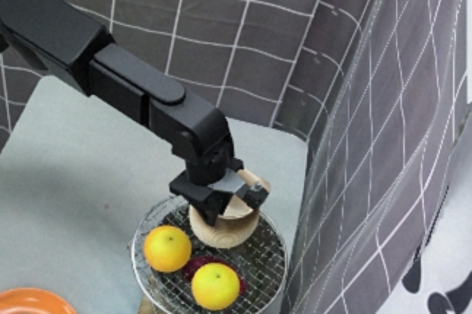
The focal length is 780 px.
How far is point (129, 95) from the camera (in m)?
1.093
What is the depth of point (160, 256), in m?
1.210
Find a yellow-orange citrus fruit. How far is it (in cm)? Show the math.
Pixel: (211, 276)
Endpoints: (191, 286), (239, 286)
Size in pixels = 239 - 191 = 48 px
Actual size ~ 7.3 cm
Distance = focal length * actual size / size in pixels = 780 * 7.3 / 48 = 118.6 cm
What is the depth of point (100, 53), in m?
1.111
